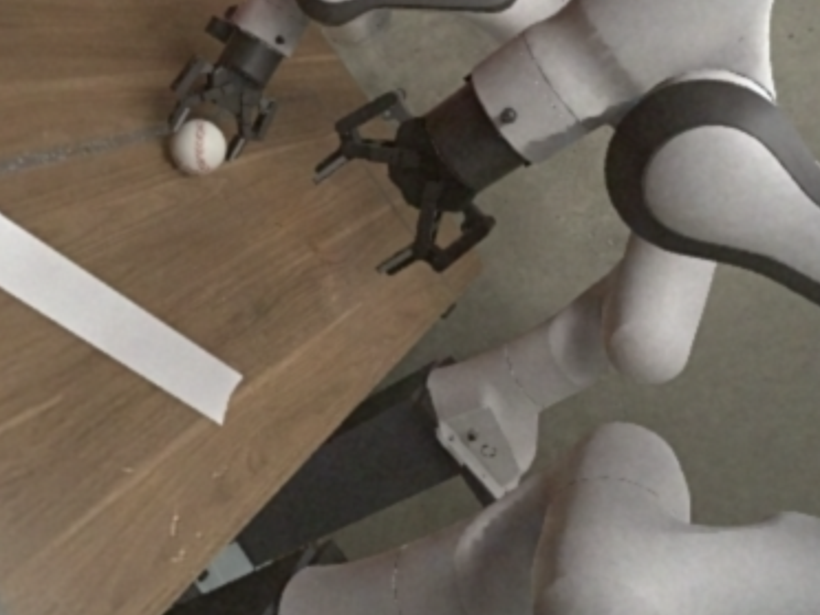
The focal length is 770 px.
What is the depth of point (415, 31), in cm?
162.2
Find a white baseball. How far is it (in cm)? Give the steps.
Location: (201, 144)
Opposite edges: (170, 146), (224, 146)
Size in pixels = 224 − 170 = 54 px
True size ≈ 7.2 cm
Distance = focal length × true size / size in pixels = 770 × 7.2 / 54 = 102.7 cm
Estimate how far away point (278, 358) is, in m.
0.999
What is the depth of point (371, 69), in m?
1.686
